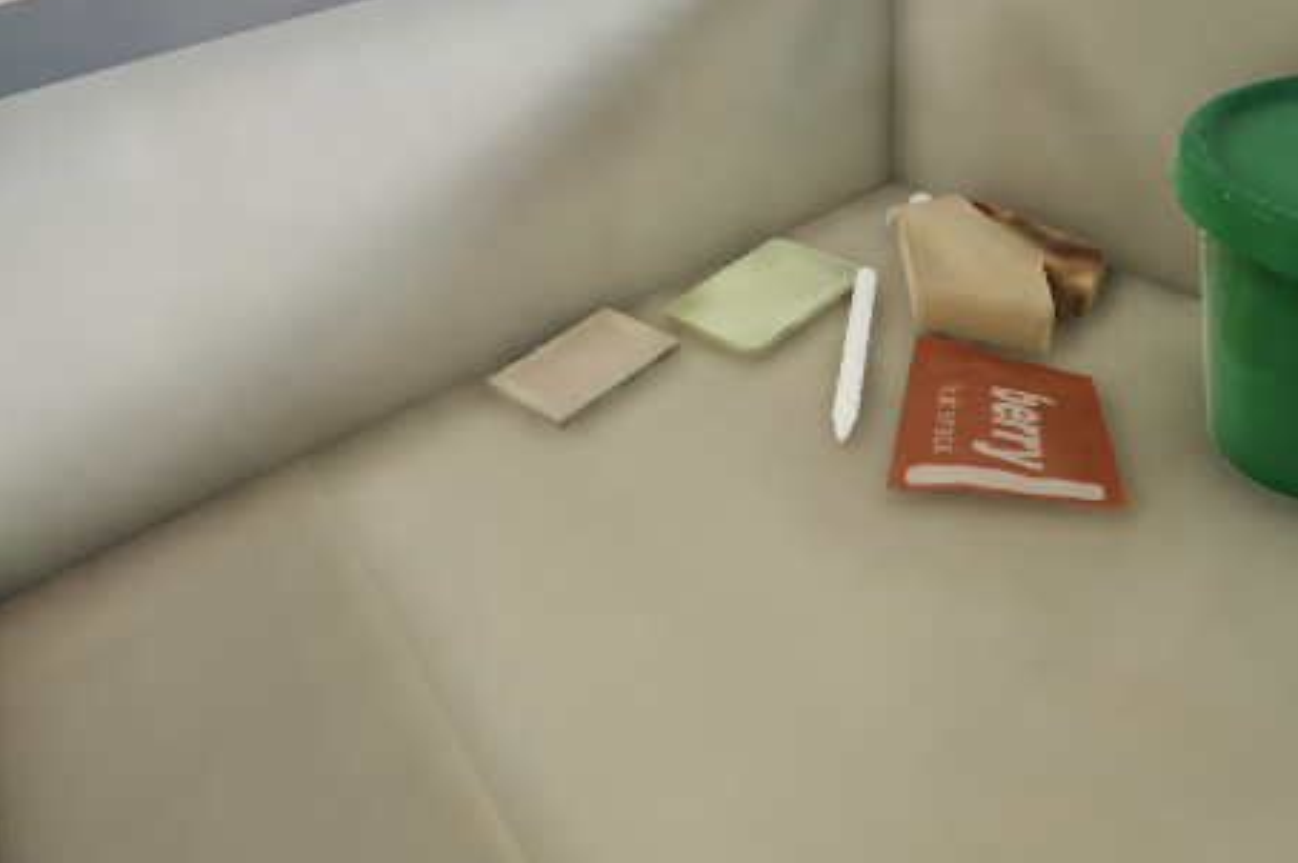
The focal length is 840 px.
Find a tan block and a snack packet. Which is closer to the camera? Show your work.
Tan block: at (953, 278), depth ≈ 24.1 cm
Snack packet: at (1036, 452), depth ≈ 19.8 cm
Depths: 19.8 < 24.1
Answer: snack packet
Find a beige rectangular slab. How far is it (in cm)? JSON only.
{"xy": [584, 355], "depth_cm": 24.5}
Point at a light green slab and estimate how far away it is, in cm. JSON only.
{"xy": [736, 304], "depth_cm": 25.7}
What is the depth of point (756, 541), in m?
0.191
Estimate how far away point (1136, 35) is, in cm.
22.8
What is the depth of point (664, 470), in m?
0.212
